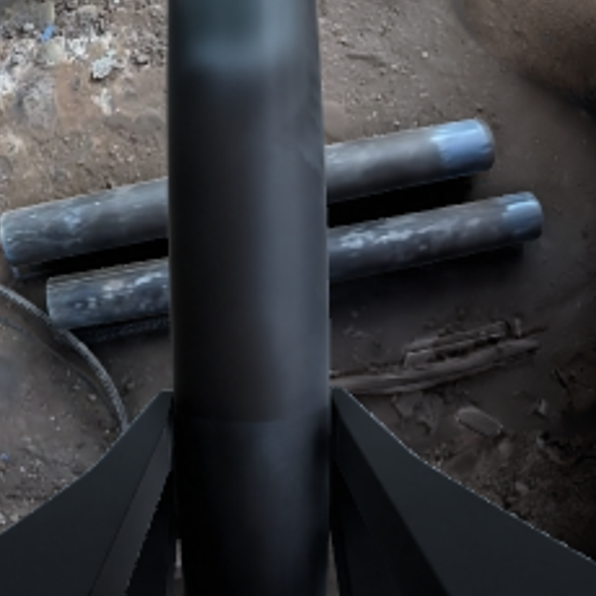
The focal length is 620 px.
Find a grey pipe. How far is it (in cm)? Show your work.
Location: (60, 218)
Opposite edges: (80, 194), (92, 250)
Size in the image = sqrt((92 - 80)^2 + (250 - 194)^2) = 57 px
Real size ≈ 3.0 cm
Distance from the camera = focal length * real size / size in the image = 620 * 3.0 / 57 = 32.6 cm
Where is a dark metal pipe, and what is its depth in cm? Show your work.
Location: (242, 465)
Opposite edges: (168, 219), (326, 216)
Size in the image = sqrt((326 - 168)^2 + (219 - 216)^2) = 158 px
Real size ≈ 2.5 cm
Distance from the camera = focal length * real size / size in the image = 620 * 2.5 / 158 = 9.8 cm
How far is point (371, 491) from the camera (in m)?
0.073
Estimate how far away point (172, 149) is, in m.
0.101
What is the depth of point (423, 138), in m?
0.313
